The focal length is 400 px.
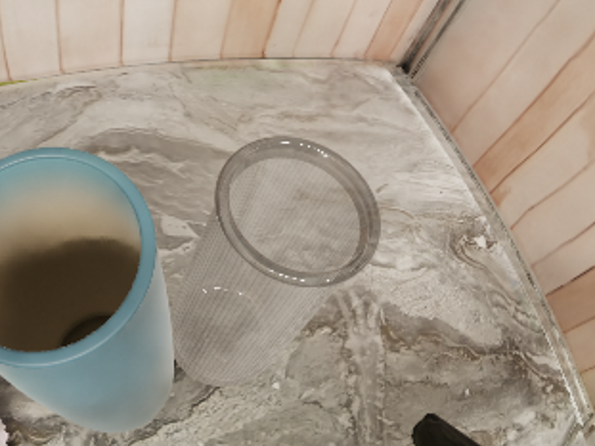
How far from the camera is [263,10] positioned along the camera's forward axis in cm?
47.6

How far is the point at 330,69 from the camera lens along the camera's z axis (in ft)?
1.79

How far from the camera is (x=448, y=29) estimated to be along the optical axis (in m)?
0.58

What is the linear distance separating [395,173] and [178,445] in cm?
37.4

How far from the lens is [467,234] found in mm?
467

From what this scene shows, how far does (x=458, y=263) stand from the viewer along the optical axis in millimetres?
438

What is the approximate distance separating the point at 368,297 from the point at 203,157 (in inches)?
8.38

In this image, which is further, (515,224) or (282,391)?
(515,224)

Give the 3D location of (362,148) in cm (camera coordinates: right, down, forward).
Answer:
(7.9, -9.0, 47.9)

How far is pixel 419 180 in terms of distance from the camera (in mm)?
485

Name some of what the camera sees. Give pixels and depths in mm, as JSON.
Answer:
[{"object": "blue vase", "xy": [37, 263], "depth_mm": 163}, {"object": "clear vase", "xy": [268, 190], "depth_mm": 195}]

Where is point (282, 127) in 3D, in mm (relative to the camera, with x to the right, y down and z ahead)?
(-17, -110, 453)

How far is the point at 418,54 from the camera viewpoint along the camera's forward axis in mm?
629

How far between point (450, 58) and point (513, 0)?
15.3 centimetres

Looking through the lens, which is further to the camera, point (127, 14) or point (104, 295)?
point (127, 14)

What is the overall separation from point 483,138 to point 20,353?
652 millimetres

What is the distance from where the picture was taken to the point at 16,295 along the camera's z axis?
0.16 metres

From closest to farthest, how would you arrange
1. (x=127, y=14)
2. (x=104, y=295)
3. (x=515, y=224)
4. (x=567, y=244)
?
(x=104, y=295) < (x=127, y=14) < (x=567, y=244) < (x=515, y=224)
